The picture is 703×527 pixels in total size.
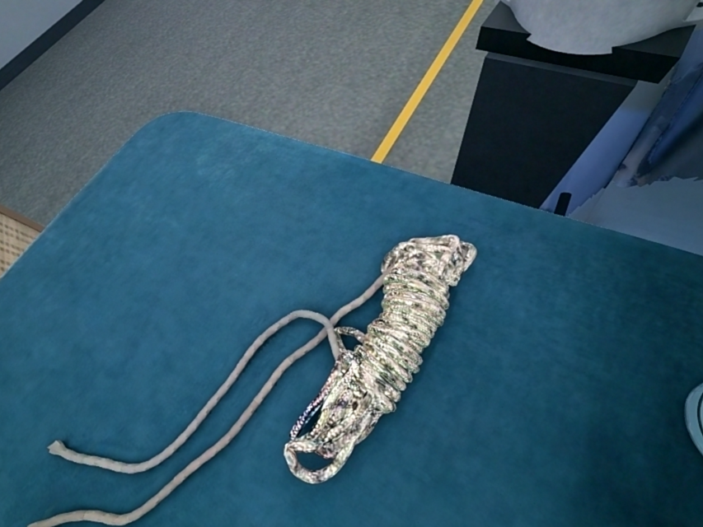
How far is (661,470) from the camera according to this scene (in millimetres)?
181

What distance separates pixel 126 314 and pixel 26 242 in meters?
0.767

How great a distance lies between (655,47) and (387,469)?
0.415 metres

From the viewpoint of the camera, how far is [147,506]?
0.193 m

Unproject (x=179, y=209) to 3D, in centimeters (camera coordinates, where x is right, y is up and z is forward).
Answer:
(-19.1, 5.9, 30.5)

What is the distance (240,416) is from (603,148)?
0.632 meters

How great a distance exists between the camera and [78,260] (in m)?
0.294

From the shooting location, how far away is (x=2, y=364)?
0.255 m

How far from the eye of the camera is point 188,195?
311 mm

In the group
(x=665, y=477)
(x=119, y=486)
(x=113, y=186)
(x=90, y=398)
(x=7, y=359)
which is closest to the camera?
(x=665, y=477)

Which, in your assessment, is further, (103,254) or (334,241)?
(103,254)

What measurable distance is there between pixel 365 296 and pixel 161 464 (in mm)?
199

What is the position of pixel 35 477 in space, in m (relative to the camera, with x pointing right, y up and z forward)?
(-0.254, -0.170, 0.213)

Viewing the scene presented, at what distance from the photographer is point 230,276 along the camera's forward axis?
0.264 meters

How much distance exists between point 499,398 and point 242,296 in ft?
0.691

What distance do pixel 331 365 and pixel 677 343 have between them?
0.226m

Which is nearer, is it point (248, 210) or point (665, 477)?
point (665, 477)

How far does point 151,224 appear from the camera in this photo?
302 millimetres

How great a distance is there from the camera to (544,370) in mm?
207

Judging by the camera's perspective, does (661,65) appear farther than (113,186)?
No

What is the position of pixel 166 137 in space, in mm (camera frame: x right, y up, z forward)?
(-240, 163, 357)

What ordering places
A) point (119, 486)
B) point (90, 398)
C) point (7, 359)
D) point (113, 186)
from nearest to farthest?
point (119, 486) < point (90, 398) < point (7, 359) < point (113, 186)

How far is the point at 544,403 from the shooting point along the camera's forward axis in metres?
0.200
